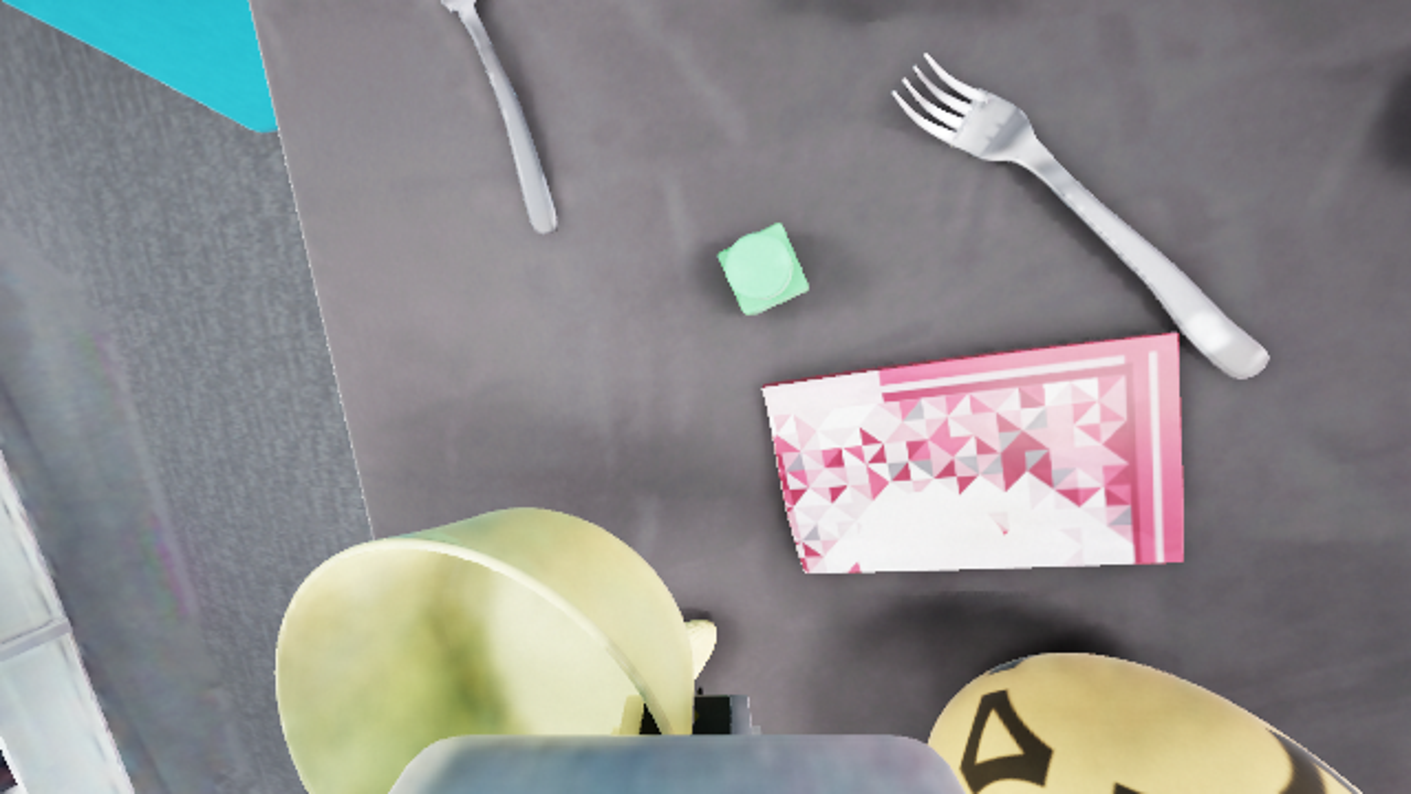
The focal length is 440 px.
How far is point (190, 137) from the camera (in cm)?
97.6
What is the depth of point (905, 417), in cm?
21.5
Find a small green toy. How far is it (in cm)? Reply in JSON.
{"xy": [777, 274], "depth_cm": 17.9}
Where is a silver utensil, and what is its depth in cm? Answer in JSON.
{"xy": [516, 133], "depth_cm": 23.4}
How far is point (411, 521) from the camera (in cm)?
31.2
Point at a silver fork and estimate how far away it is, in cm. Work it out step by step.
Position in the image: (984, 137)
Endpoints: (917, 74), (1267, 359)
Span in the image = sqrt((1267 - 917)**2 + (359 - 74)**2) = 451 px
Physical span ~ 18.9 cm
Distance = focal length * physical span / span in the image = 440 * 18.9 / 451 = 18.4 cm
